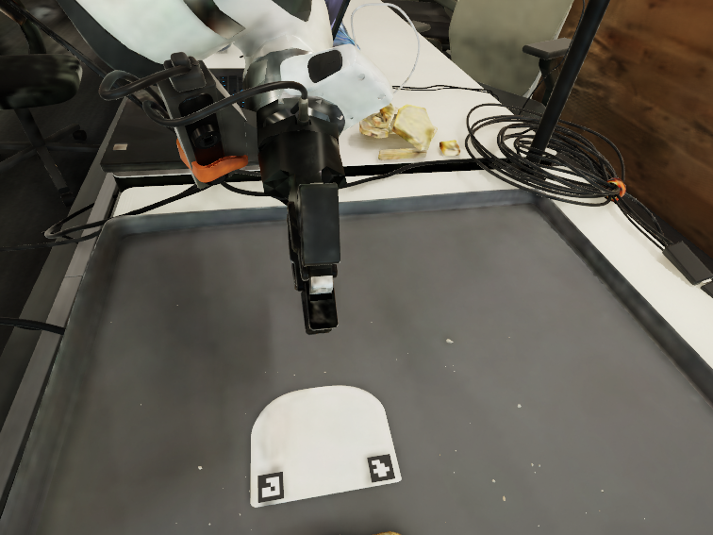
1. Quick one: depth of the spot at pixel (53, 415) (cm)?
33.2
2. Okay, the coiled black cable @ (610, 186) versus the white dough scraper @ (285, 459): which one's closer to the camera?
white dough scraper
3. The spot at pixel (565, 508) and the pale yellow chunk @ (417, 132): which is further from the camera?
pale yellow chunk @ (417, 132)
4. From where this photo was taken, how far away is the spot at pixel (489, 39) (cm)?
154.8
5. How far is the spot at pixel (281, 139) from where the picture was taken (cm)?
32.6
